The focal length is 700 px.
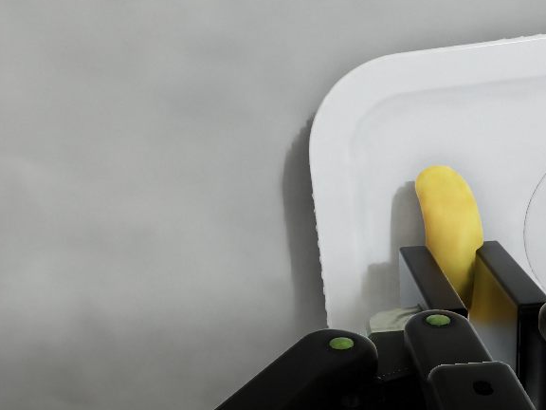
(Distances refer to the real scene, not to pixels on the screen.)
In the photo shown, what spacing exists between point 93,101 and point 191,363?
91 millimetres

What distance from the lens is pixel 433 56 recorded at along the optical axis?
0.585 ft

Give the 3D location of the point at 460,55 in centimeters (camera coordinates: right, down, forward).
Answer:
(4.8, -3.8, 17.8)

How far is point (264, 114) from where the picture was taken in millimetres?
216

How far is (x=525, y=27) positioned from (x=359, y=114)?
0.066m

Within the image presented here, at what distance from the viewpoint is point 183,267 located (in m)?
0.226

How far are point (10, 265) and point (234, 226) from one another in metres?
0.075

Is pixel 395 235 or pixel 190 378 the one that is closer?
pixel 395 235

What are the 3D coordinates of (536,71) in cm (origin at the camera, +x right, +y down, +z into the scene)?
(6.7, -3.4, 17.8)

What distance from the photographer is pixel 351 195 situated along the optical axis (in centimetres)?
18.6

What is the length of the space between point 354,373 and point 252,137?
0.117m

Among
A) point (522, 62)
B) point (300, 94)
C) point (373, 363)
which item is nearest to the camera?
point (373, 363)

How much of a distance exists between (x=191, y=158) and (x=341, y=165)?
5.7 centimetres

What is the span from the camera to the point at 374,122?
0.603ft

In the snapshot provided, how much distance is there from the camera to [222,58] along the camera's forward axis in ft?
0.703

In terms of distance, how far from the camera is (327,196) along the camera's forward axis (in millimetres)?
186

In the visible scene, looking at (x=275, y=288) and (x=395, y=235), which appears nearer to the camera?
(x=395, y=235)

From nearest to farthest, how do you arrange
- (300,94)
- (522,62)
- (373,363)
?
(373,363) < (522,62) < (300,94)

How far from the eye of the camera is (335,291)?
0.190 m

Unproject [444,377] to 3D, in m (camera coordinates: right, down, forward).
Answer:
(0.024, 0.024, 0.098)

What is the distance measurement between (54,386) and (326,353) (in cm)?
14.9

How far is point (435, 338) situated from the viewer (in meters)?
0.118

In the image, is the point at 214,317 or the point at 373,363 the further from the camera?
the point at 214,317
